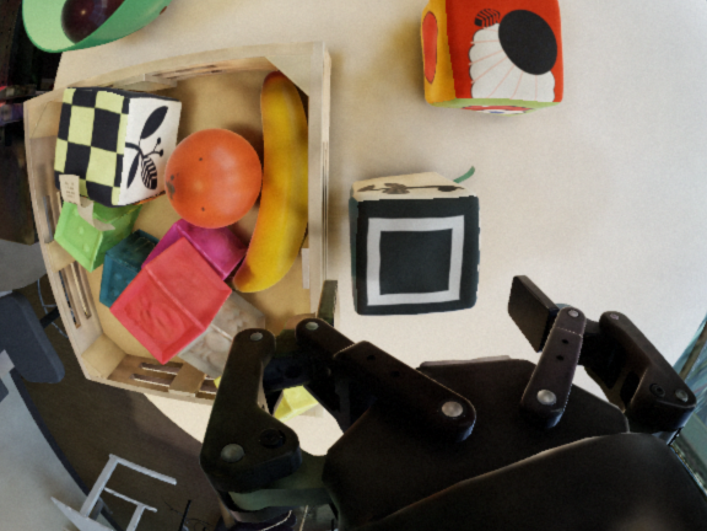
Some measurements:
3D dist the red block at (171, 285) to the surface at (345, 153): 16.0 cm
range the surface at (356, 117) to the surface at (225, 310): 18.6 cm
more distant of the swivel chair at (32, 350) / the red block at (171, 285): the swivel chair
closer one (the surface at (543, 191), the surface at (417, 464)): the surface at (417, 464)
